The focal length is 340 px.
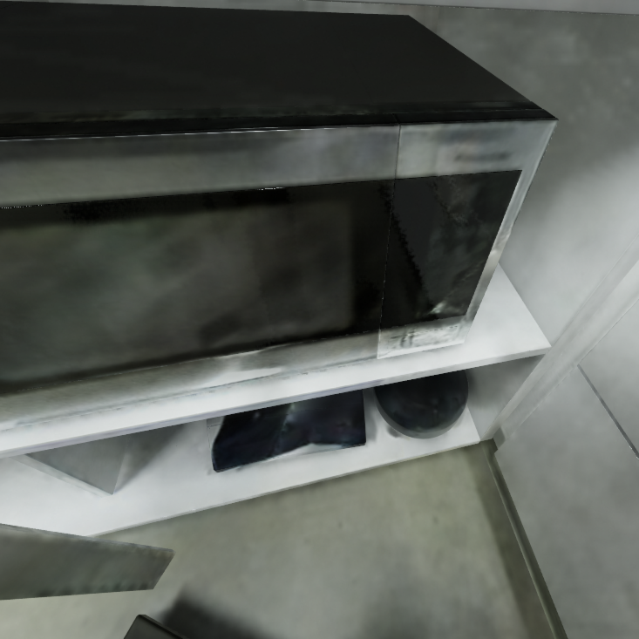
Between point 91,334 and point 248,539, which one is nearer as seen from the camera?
point 91,334

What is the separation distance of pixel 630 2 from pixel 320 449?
75.3 centimetres

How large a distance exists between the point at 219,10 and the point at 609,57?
46.9 cm

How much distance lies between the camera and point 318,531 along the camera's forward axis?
0.83 metres

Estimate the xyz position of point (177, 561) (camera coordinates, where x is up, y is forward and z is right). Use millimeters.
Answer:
(-405, 849, -224)

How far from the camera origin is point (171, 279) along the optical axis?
0.923 feet

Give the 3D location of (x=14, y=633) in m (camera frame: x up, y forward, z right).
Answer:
(-0.464, 0.843, -0.460)

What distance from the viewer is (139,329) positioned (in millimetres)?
331

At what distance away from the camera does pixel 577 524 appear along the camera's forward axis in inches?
19.63

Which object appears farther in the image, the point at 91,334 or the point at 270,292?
the point at 91,334

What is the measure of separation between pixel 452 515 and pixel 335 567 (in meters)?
0.25

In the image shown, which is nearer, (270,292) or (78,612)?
(270,292)

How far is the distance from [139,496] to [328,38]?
812 mm

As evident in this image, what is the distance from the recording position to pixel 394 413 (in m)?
0.70

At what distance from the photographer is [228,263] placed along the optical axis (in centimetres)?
27.1

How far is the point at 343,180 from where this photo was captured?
0.21 m

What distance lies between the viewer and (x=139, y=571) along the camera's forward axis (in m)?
0.25
